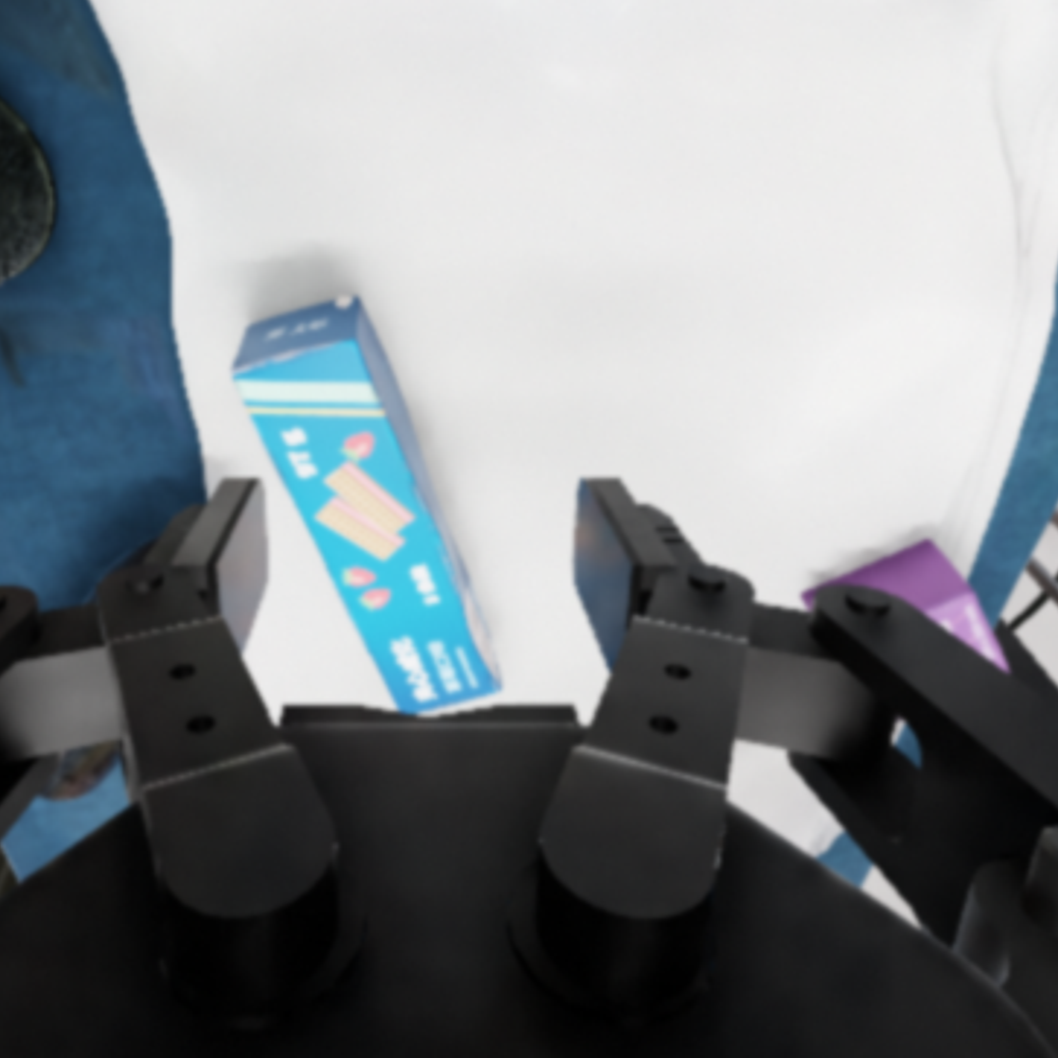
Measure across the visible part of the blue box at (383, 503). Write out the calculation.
True span ~ 6.2 cm
Edges: (309, 533), (434, 484)
Span in the image = sqrt((434 - 309)**2 + (533 - 484)**2) = 134 px
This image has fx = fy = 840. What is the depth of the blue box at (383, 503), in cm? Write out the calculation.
Distance = focal length * true span / span in the image = 840 * 6.2 / 134 = 38.9 cm
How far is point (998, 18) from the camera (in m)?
0.29
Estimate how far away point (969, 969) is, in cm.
6.0
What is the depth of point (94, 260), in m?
0.34
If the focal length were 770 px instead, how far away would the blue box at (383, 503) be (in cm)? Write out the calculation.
Distance = focal length * true span / span in the image = 770 * 6.2 / 134 = 35.6 cm
